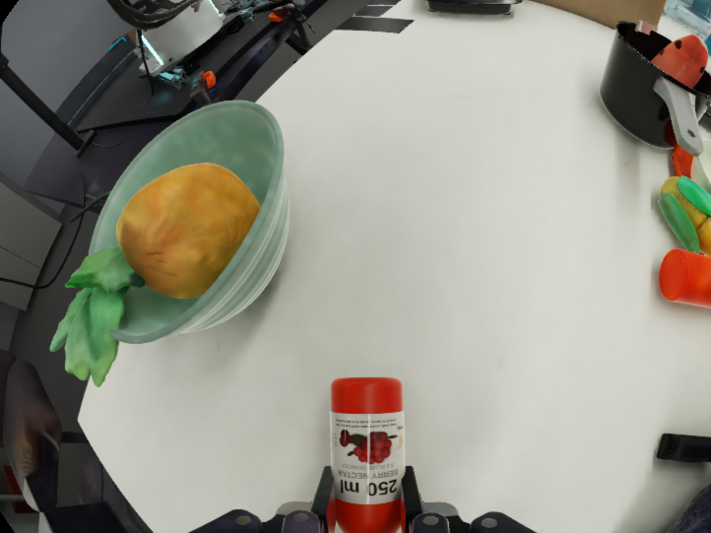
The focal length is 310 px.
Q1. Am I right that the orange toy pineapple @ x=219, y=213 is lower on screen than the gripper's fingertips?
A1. No.

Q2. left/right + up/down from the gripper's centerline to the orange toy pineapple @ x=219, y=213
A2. To aim the arm at the orange toy pineapple @ x=219, y=213, jog it 8.3 centimetres left and 13.3 centimetres up.

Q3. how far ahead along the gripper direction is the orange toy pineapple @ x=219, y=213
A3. The approach-axis offset between the TCP and the orange toy pineapple @ x=219, y=213 is 1.8 centimetres.

